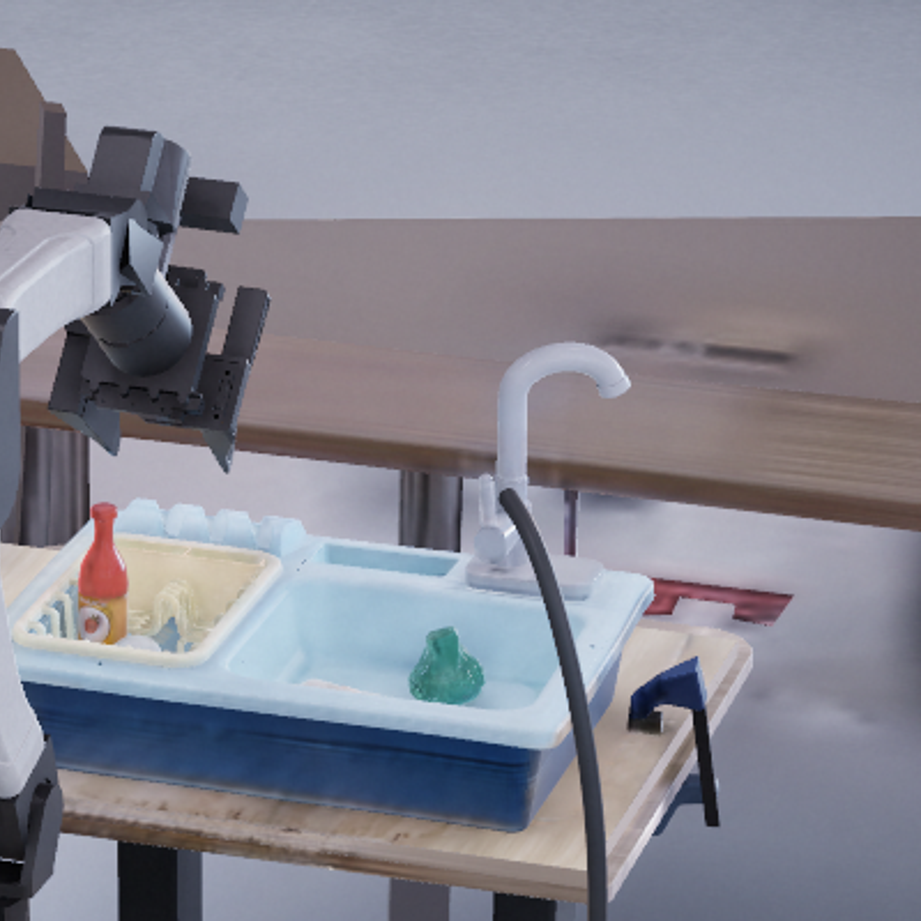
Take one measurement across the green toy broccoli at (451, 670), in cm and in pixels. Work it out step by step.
Physical size ≈ 4.6 cm
Edge pixels: (419, 656), (483, 684)
Size in pixels = sqrt((483 - 419)^2 + (684 - 656)^2) = 70 px
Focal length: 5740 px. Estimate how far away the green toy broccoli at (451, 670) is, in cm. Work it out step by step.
Distance = focal length * physical size / size in pixels = 5740 * 4.6 / 70 = 377.2 cm
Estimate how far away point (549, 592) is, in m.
3.288
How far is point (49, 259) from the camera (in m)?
3.372
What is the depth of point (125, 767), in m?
3.727
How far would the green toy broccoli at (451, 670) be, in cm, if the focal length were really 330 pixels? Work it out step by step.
Distance = focal length * physical size / size in pixels = 330 * 4.6 / 70 = 21.7 cm
